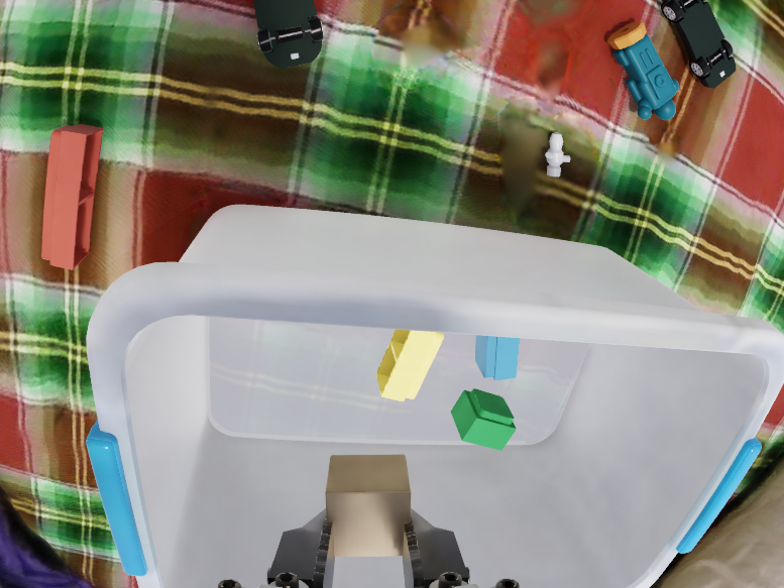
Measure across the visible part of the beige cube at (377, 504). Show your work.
Physical size ≈ 2.6 cm
Opposite edges: (326, 506), (410, 504)
Size in pixels = √((410 − 326)² + (506 − 504)²) = 84 px
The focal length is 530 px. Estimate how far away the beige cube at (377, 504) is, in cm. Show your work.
Depth = focal length × physical size / size in pixels = 530 × 2.6 / 84 = 16.4 cm
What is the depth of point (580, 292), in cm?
18.9
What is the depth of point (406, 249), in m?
0.205
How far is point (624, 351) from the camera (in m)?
0.273
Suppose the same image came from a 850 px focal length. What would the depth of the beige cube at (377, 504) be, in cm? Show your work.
Depth = focal length × physical size / size in pixels = 850 × 2.6 / 84 = 26.3 cm
